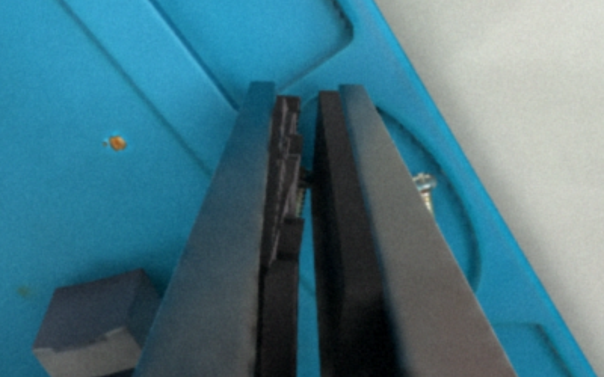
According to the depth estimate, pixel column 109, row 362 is 10.7 cm from the camera.
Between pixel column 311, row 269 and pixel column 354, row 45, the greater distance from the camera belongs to pixel column 311, row 269.
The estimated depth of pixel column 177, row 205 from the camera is 10.8 cm.
